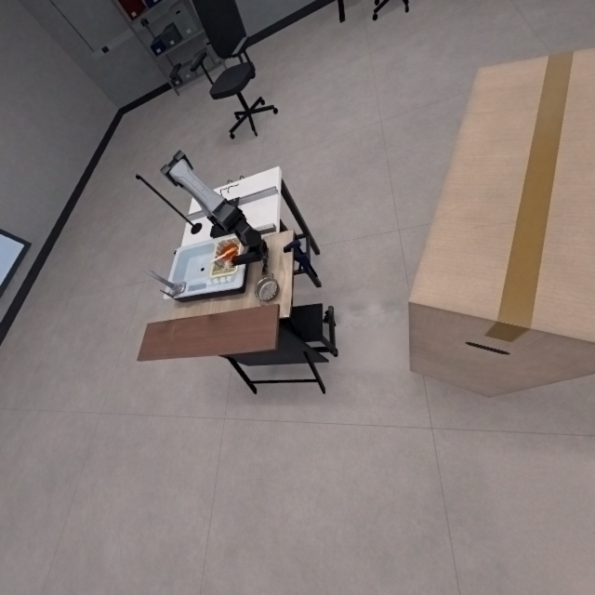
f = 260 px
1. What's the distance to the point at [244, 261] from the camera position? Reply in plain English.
Seen from the camera, the point at [244, 261] lies at a depth of 903 mm.
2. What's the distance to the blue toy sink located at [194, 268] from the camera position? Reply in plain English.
Seen from the camera, the blue toy sink located at [194, 268] lies at a depth of 1193 mm.
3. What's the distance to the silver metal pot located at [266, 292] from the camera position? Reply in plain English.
Seen from the camera, the silver metal pot located at [266, 292] lies at a depth of 1008 mm.
